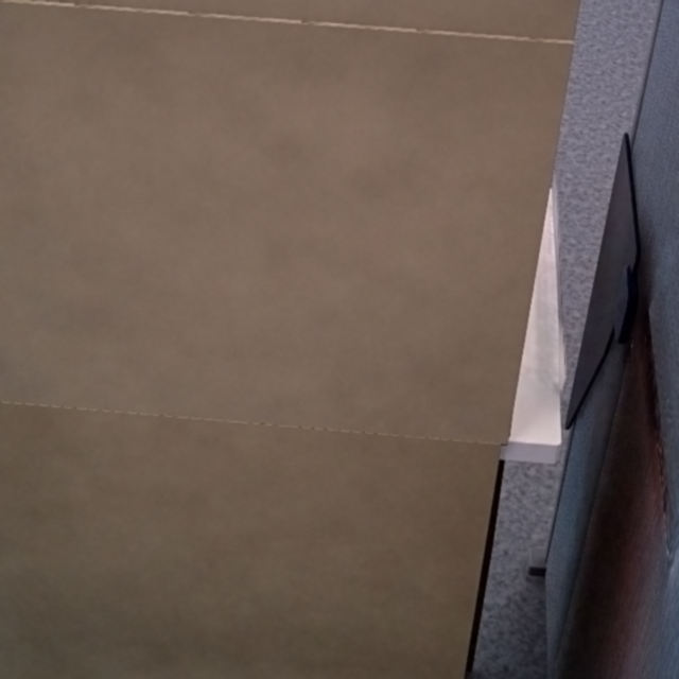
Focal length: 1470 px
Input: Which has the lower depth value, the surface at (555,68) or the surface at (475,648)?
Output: That's the surface at (555,68).
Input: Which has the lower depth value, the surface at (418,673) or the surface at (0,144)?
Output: That's the surface at (0,144).
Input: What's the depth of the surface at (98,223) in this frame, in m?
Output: The depth is 0.860 metres.
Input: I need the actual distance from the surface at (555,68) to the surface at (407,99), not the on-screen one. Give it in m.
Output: I'd say 0.079 metres.
